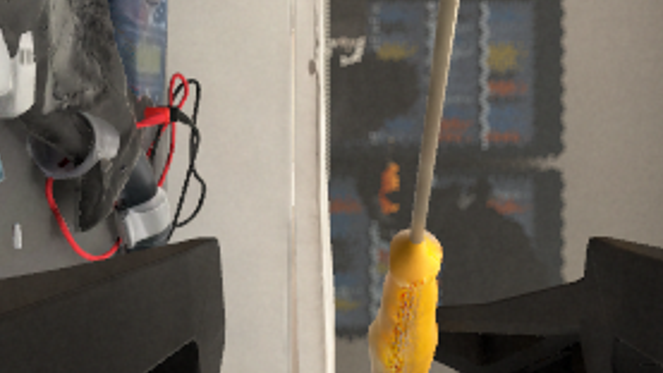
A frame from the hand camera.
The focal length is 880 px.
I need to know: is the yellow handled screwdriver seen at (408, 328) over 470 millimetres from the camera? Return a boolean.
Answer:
false
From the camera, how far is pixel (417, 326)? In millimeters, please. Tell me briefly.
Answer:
Looks like 262 millimetres.
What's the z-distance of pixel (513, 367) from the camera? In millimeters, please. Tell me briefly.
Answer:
Looks like 347 millimetres.
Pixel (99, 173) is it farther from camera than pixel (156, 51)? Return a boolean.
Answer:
false
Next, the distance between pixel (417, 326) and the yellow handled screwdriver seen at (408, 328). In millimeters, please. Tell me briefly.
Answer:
Around 3 millimetres, point to point.
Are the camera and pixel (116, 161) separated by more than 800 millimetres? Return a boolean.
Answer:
false
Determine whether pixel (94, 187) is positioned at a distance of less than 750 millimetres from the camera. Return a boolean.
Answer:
true
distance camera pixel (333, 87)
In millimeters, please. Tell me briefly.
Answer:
Its depth is about 753 millimetres.
